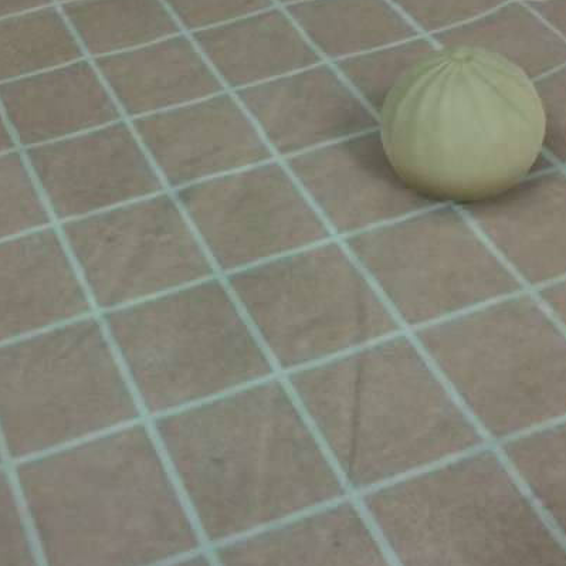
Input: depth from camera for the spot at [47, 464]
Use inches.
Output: 13.4
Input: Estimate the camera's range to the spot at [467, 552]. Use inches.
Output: 12.3
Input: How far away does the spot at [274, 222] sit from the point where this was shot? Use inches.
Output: 16.2
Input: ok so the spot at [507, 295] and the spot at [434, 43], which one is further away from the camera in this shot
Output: spot at [434, 43]
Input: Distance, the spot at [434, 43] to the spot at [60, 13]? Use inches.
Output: 6.0
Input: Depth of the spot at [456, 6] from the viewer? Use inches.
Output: 19.9
